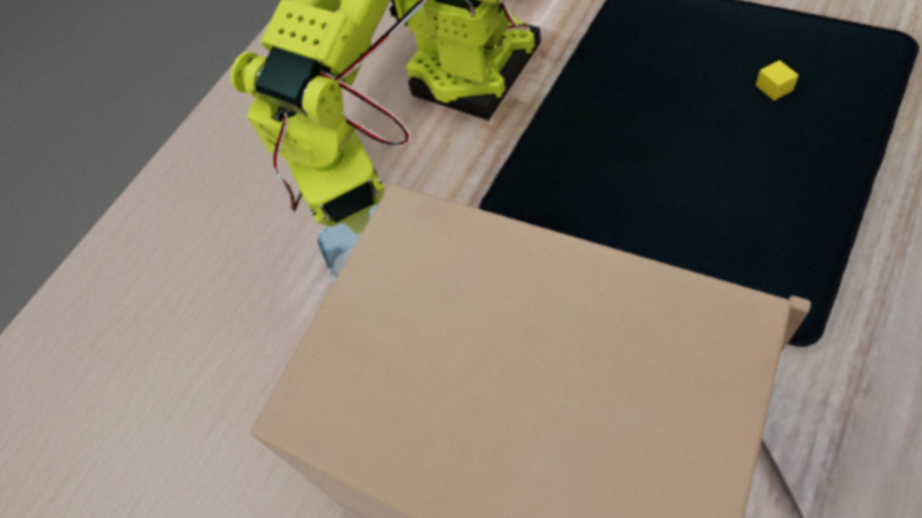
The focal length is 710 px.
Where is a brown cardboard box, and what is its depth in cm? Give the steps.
Position in the image: (586, 404)
Edge pixels: (288, 365), (749, 493)
Apparent size = √((749 - 288)² + (493 - 365)²) = 478 px
Physical size ≈ 20.0 cm
Depth = focal length × physical size / apparent size = 710 × 20.0 / 478 = 29.7 cm
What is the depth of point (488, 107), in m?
0.59
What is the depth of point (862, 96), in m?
0.53
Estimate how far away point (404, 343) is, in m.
0.34
